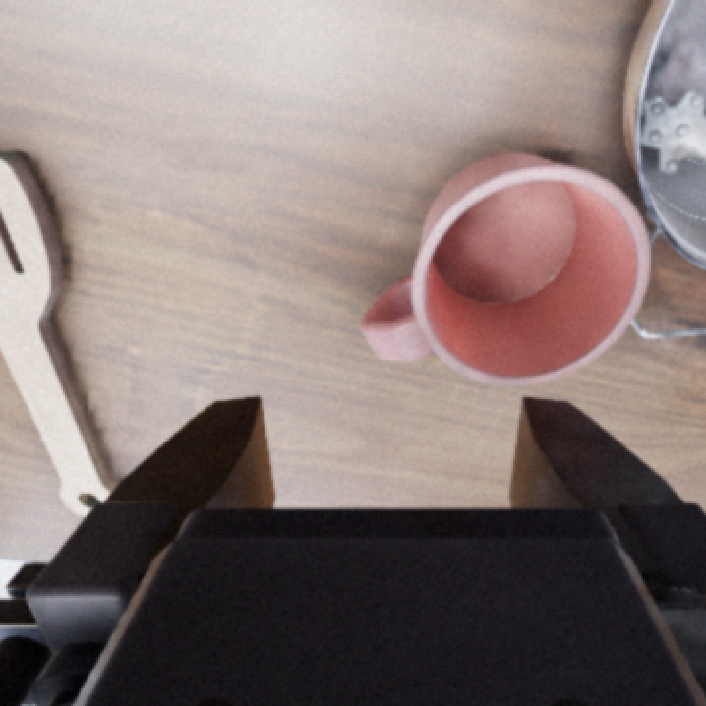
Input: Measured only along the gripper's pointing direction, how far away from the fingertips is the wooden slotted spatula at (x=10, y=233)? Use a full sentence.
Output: Looking down the gripper's axis, the fingertips are behind the wooden slotted spatula by 68 mm.
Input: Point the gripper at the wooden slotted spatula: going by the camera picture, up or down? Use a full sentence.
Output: In my own camera frame, to point at the wooden slotted spatula I have to go up.
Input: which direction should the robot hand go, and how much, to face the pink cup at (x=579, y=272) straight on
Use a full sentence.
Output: The alignment correction needed for the pink cup in the gripper's own frame is 56 mm to the right and 17 mm up.
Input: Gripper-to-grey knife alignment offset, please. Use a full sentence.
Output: Before approaching the grey knife, the arm must first move 77 mm to the right and 53 mm up.
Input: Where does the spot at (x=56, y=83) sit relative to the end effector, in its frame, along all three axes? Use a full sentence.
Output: The fingertips will meet the spot at (x=56, y=83) after a gripper-frame move of 94 mm to the left, 68 mm up and 72 mm forward.
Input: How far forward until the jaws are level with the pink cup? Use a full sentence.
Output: The gripper's remaining advance to be level with the pink cup is 66 mm.
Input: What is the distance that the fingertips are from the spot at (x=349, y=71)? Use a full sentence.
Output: The distance from the fingertips to the spot at (x=349, y=71) is 102 mm.
